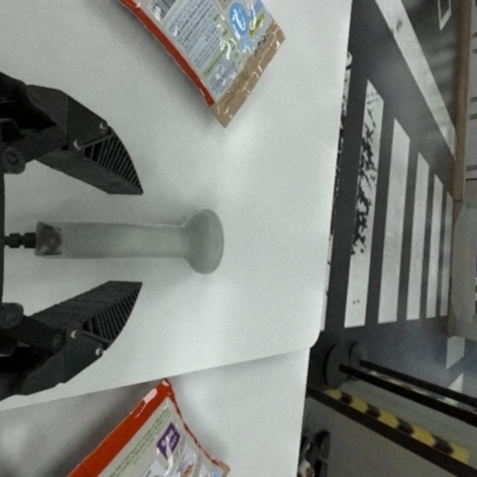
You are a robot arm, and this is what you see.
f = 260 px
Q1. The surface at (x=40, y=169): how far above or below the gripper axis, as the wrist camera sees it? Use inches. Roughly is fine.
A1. In the wrist view, the vertical jog that puts the tool tip in line with the surface at (x=40, y=169) is 2 in up.

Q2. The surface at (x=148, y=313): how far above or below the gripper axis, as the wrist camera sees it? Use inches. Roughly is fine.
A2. In the wrist view, the vertical jog that puts the tool tip in line with the surface at (x=148, y=313) is 3 in down.

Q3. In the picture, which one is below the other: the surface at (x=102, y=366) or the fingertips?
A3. In the picture, the surface at (x=102, y=366) is below the fingertips.

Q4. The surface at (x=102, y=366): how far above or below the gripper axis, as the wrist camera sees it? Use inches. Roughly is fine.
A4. In the wrist view, the vertical jog that puts the tool tip in line with the surface at (x=102, y=366) is 5 in down.

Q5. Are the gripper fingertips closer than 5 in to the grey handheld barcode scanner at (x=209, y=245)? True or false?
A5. True.

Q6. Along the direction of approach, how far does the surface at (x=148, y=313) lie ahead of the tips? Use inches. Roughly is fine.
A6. The axial distance from the jaws to the surface at (x=148, y=313) is 3 in.

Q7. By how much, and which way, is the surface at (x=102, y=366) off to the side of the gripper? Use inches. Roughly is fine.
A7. To line the gripper up with the surface at (x=102, y=366), it needs to move 2 in to the left.

